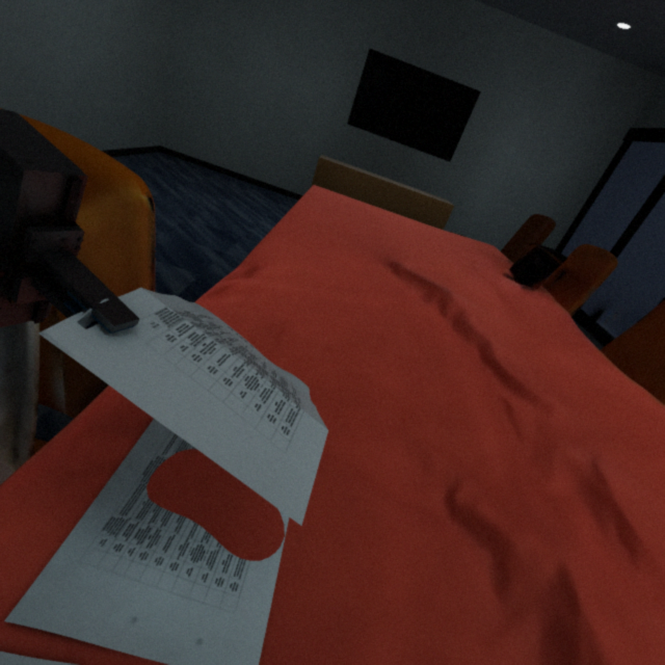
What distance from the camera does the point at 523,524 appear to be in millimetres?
545

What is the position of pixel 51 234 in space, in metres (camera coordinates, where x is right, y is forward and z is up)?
(-0.203, 0.271, 0.071)

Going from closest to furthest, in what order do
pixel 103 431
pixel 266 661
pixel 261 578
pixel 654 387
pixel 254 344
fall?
pixel 266 661
pixel 261 578
pixel 103 431
pixel 254 344
pixel 654 387

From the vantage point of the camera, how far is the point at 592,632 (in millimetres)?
402

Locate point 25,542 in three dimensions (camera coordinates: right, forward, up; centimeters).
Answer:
(-29.6, 36.2, -20.3)

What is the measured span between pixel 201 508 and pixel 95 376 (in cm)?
38.9

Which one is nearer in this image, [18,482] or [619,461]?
[18,482]

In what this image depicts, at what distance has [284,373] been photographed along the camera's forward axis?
54.8cm

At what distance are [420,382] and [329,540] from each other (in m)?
0.45

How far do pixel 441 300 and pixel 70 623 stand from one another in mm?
1185

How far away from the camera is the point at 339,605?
1.320ft

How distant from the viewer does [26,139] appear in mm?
268

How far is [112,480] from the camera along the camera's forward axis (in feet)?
1.43

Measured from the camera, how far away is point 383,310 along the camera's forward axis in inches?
43.97

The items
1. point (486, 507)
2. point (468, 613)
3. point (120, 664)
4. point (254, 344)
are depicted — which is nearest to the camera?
point (120, 664)

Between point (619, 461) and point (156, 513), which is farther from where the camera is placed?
point (619, 461)

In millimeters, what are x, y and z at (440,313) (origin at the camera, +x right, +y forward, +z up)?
(344, 1203, 61)

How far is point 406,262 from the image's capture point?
1.64m

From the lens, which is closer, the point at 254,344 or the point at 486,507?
the point at 486,507

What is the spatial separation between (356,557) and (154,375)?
0.34 m

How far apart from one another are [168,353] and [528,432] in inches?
29.46

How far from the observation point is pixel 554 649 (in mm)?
393

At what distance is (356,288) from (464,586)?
0.87 m
